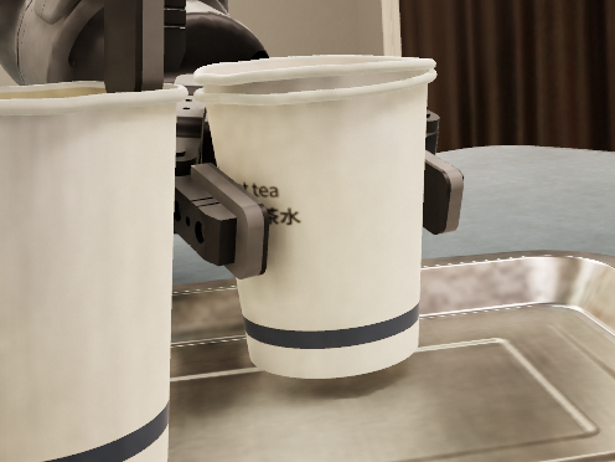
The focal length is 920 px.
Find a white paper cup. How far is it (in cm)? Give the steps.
Location: (371, 178)
Edge pixels: (315, 90), (339, 377)
Size in pixels = √((339 − 315)² + (377 − 90)²) = 288 px
Actual size ≈ 8.6 cm
Depth = focal length × actual size ÷ size in pixels = 920 × 8.6 ÷ 288 = 27.5 cm
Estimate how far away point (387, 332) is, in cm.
27.6
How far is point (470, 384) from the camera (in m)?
0.28
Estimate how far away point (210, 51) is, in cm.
36.1
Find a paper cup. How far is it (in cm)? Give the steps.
Location: (320, 77)
Edge pixels: (196, 82), (435, 63)
Size in pixels = √((435 − 196)² + (82 − 63)²) = 240 px
Actual size ≈ 7.0 cm
Depth = focal length × actual size ÷ size in pixels = 920 × 7.0 ÷ 240 = 26.8 cm
